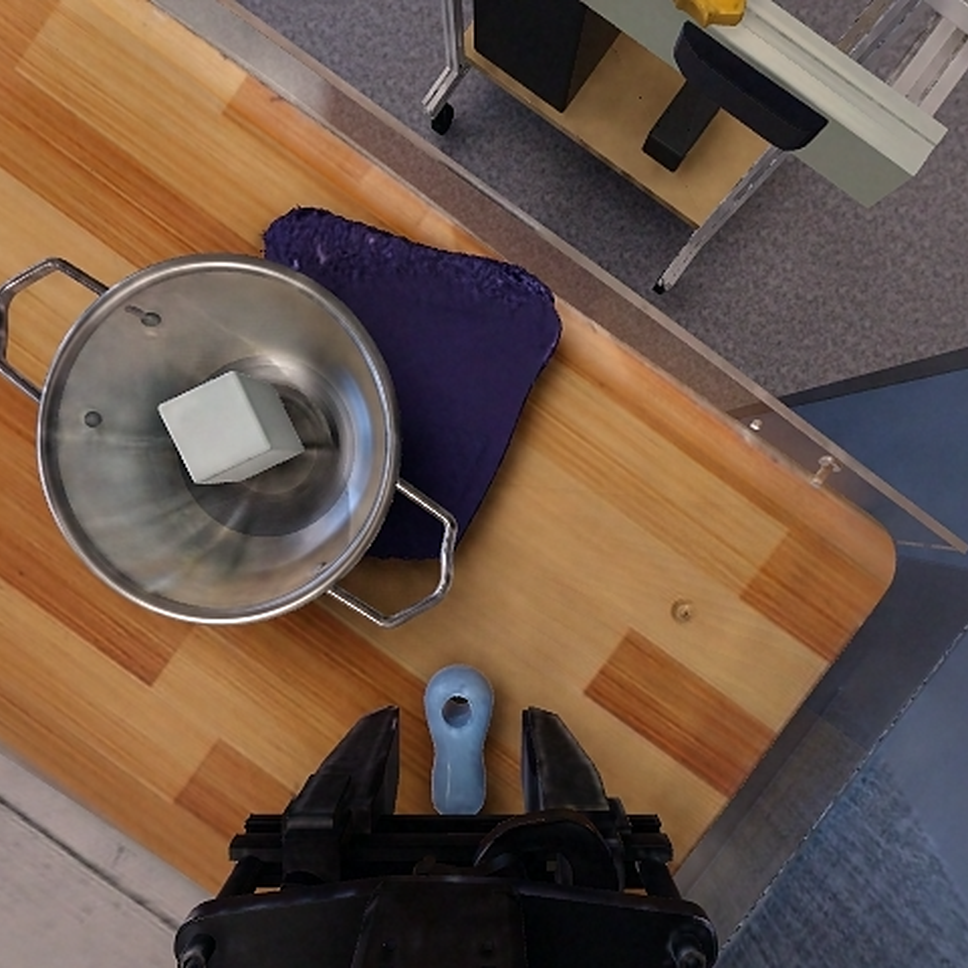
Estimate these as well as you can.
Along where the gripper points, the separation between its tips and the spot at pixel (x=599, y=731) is 0.6 inches.
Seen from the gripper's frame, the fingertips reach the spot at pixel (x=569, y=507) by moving 1.5 inches to the right, 3.0 inches up and 0.6 inches forward.
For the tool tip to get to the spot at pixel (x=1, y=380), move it 6.5 inches to the left, 4.8 inches up and 0.7 inches forward.
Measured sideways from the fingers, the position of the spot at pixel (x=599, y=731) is 1.9 inches to the right.
